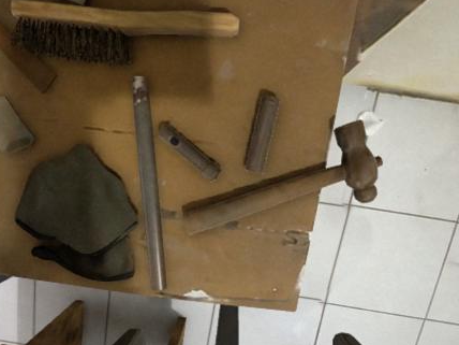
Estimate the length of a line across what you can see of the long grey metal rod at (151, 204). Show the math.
Real span ≈ 23.5 cm
Endpoints: (139, 76), (159, 290)
Span in the image = √((159 − 139)² + (290 − 76)²) = 215 px
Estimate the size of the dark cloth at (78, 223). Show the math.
Real span ≈ 15.0 cm
Endpoints: (47, 160), (107, 281)
Span in the image = √((107 − 47)² + (281 − 160)²) = 135 px
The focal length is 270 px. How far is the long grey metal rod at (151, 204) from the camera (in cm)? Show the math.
Depth = focal length × real span ÷ span in the image = 270 × 23.5 ÷ 215 = 29.5 cm
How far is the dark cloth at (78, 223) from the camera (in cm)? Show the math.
Depth = focal length × real span ÷ span in the image = 270 × 15.0 ÷ 135 = 30.0 cm
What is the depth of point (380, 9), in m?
0.306
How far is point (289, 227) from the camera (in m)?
0.310
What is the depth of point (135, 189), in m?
0.308
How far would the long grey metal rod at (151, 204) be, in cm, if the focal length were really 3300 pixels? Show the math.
Depth = focal length × real span ÷ span in the image = 3300 × 23.5 ÷ 215 = 360.7 cm
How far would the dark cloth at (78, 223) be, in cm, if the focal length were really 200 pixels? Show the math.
Depth = focal length × real span ÷ span in the image = 200 × 15.0 ÷ 135 = 22.2 cm
